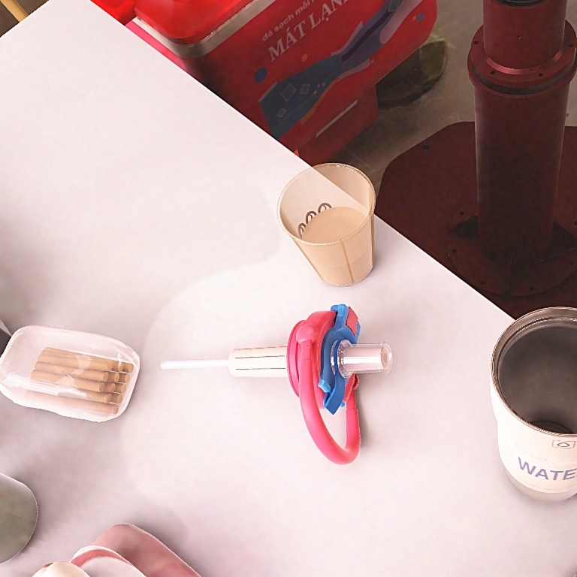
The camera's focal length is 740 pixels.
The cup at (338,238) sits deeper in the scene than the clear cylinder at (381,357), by 99 mm.
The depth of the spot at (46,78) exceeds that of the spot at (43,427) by 265 mm.
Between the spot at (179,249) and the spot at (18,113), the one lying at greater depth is the spot at (18,113).
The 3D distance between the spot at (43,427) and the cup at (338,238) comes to 355 mm.
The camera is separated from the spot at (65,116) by 976 mm.
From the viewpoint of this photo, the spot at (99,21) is 1055 mm away.
